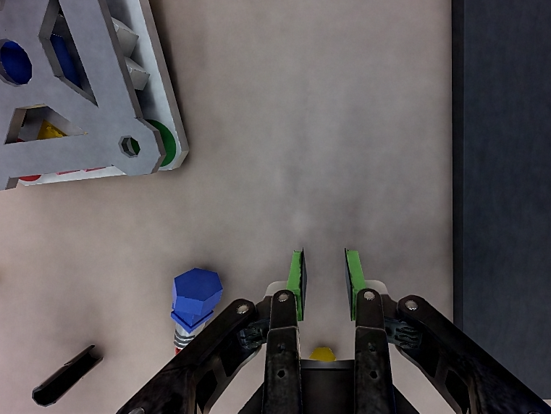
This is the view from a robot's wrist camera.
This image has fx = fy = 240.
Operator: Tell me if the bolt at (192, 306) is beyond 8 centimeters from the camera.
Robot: yep
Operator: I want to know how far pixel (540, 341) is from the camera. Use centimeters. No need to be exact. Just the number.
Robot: 14
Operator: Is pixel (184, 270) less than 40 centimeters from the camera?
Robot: yep
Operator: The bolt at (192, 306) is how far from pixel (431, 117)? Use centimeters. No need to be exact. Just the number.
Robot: 20
